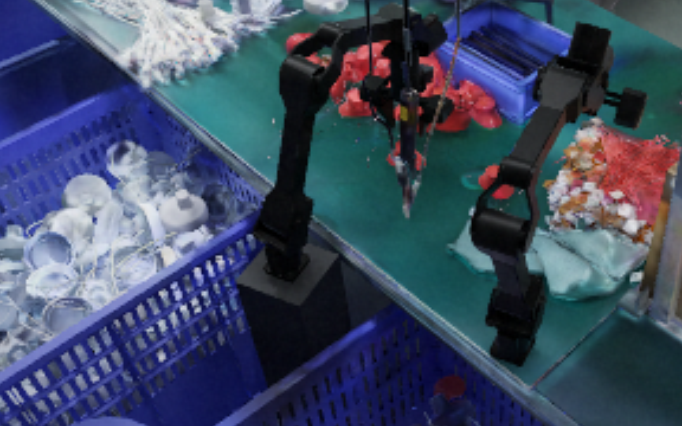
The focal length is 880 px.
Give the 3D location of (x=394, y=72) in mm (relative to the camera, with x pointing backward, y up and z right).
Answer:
(-1699, 264, 104)

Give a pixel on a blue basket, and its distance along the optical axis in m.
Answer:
(197,410), 2.254 m

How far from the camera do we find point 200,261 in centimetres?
196.6

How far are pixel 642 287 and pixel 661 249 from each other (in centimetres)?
11.9

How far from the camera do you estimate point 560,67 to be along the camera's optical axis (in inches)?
50.40

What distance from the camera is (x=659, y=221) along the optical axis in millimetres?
1436

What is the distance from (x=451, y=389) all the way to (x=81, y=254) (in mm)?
959

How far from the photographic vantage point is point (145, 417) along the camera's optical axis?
213.5cm

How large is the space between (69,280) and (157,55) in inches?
22.23

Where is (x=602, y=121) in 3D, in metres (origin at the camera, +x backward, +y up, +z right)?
(-1.876, 0.201, 0.566)

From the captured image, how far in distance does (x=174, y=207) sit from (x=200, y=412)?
52.6 cm

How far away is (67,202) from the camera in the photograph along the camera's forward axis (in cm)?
241.5

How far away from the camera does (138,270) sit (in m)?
2.222

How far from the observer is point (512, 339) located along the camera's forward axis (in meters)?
1.424

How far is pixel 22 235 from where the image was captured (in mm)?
2391
